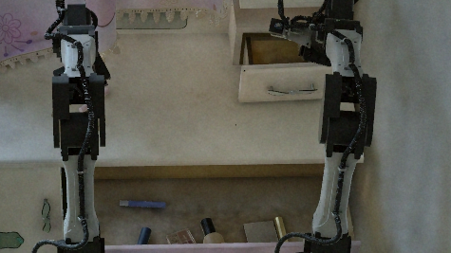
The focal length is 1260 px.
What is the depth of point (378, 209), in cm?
273.5
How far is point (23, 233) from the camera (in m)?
2.822
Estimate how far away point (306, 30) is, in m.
2.566
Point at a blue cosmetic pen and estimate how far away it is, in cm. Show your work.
Position in the image: (154, 205)
Edge pixels: (119, 203), (165, 205)
Size in the image = sqrt((165 - 119)**2 + (205 - 203)**2) = 46 px
Actual size ~ 9.8 cm
Depth = focal length * actual size / size in the image = 1260 * 9.8 / 46 = 268.4 cm
